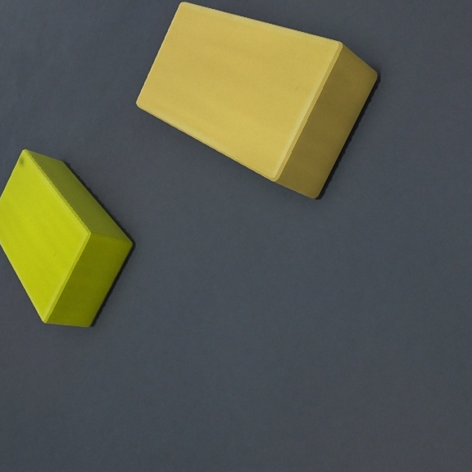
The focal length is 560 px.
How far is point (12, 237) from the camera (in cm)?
17.9
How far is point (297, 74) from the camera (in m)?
0.11
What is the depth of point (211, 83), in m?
0.13
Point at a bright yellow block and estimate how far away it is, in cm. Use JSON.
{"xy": [53, 258], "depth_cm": 16.0}
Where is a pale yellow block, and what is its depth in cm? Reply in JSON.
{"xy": [233, 97], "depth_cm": 12.4}
